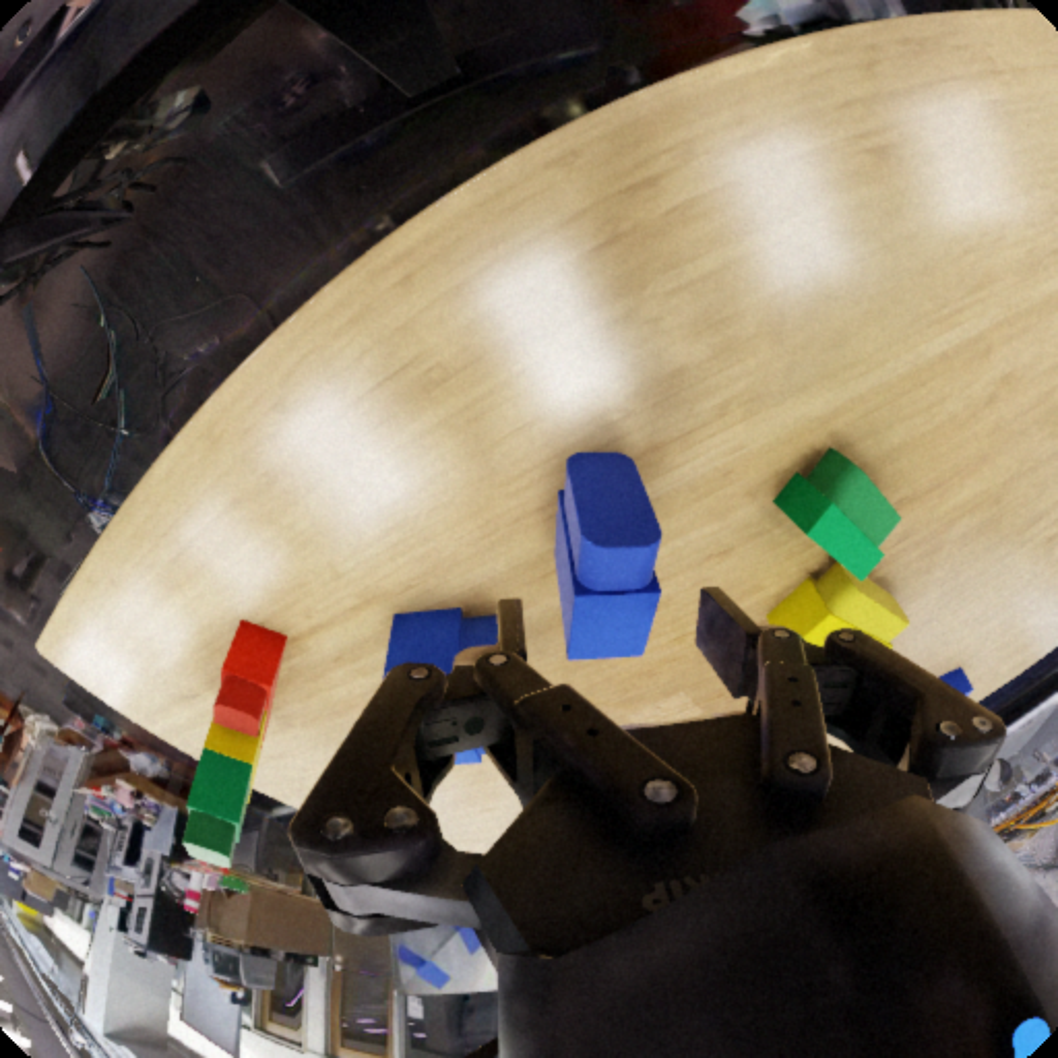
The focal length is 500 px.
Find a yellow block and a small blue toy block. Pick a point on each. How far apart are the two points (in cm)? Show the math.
Yellow block: pixel (218, 732), depth ~ 23.7 cm
Small blue toy block: pixel (602, 623), depth ~ 18.0 cm
Gap in the image plane ~ 22.5 cm
Depth gap = 23.7 - 18.0 = 5.7 cm
Straight-line distance = sqrt(gap in the image plane**2 + depth gap**2) = sqrt(22.5**2 + 5.7**2) = 23.2 cm
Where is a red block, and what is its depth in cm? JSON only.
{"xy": [255, 676], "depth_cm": 24.6}
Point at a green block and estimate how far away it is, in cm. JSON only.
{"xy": [213, 790], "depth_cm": 21.2}
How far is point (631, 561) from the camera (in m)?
0.163
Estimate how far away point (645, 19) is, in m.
0.527
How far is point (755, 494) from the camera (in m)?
0.225
